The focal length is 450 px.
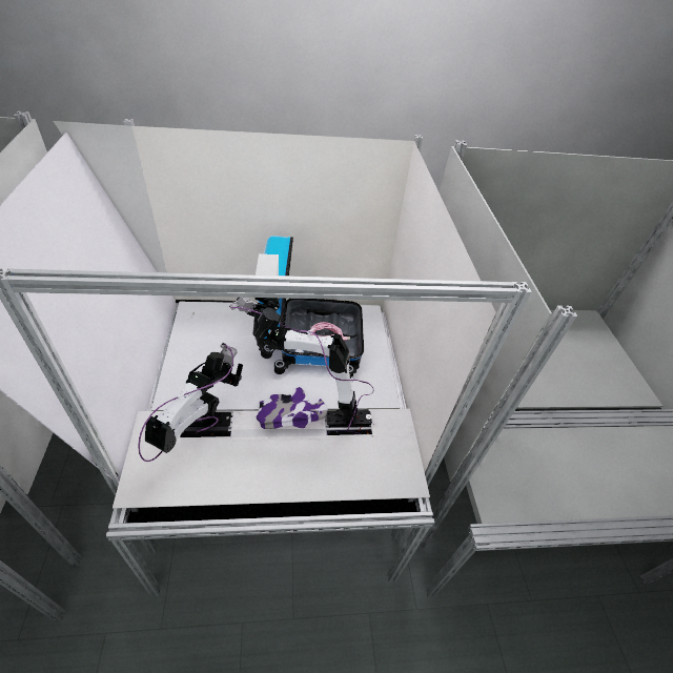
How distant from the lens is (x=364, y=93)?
2814 mm

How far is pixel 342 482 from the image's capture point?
1795 millimetres

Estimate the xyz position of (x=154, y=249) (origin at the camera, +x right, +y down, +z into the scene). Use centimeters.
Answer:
(-89.9, -42.7, 222.1)

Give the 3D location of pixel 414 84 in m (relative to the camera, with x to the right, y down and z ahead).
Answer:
(0.487, -1.566, 2.804)

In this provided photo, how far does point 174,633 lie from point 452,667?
1275 millimetres

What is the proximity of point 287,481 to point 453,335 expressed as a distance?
2.818 feet

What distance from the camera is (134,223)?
2108 mm

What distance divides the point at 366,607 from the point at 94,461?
1.452 meters

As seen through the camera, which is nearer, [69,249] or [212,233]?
[69,249]

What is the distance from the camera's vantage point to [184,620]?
2.078 metres

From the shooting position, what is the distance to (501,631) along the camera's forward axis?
2.172 metres

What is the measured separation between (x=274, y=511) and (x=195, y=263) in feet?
4.213

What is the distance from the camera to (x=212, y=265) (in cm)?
232.5

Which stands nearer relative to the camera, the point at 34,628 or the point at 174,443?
the point at 174,443

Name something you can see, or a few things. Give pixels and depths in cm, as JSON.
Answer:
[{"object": "purple camouflage folded clothing", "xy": [281, 415], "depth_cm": 189.7}]

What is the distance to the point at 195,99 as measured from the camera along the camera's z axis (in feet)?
9.043

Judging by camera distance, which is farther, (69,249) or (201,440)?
(201,440)

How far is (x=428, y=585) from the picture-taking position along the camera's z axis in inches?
87.45
